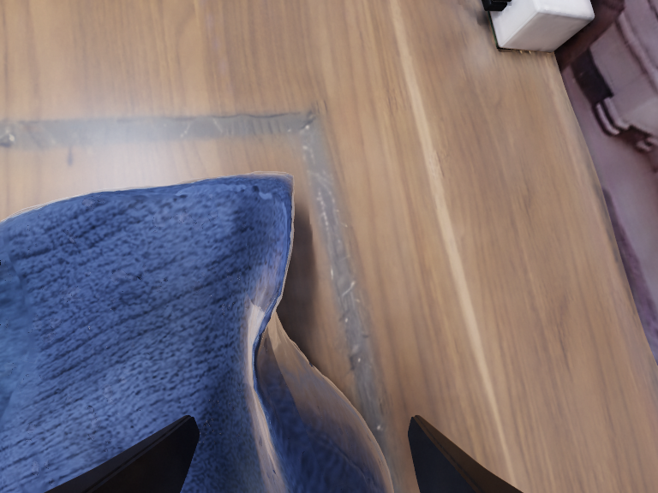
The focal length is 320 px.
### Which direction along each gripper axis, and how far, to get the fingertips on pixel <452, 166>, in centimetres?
11.6 cm to the right, 2.3 cm up and 21.1 cm forward

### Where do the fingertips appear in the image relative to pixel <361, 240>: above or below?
below

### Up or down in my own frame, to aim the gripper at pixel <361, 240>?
down

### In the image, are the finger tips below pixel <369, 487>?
no

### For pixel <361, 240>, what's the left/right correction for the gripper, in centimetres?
3.3 cm to the right

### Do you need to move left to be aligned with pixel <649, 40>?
no

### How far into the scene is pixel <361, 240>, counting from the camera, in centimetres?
24.5 cm

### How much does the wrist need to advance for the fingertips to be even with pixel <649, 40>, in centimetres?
24.4 cm

